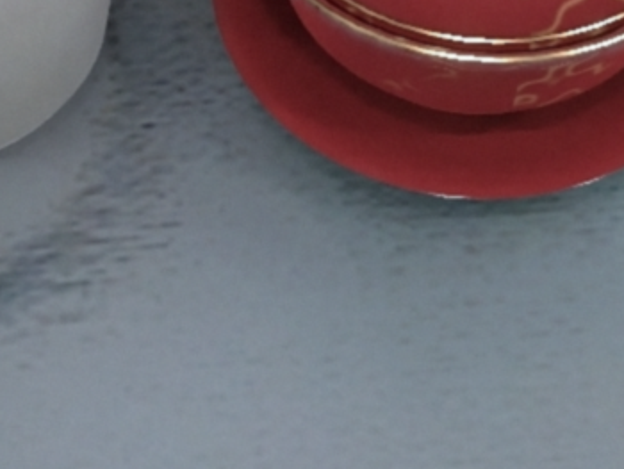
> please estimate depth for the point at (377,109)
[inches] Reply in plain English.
18.7 inches, roughly.
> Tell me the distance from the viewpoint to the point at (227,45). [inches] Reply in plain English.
Approximately 18.5 inches.
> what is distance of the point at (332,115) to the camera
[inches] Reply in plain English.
Its depth is about 18.5 inches.
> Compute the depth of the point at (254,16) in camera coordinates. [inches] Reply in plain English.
Maybe 18.9 inches.
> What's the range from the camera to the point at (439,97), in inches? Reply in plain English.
Its depth is about 17.5 inches.
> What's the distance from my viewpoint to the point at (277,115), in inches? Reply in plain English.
Maybe 18.1 inches.
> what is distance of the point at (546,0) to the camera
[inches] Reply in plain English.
16.3 inches.
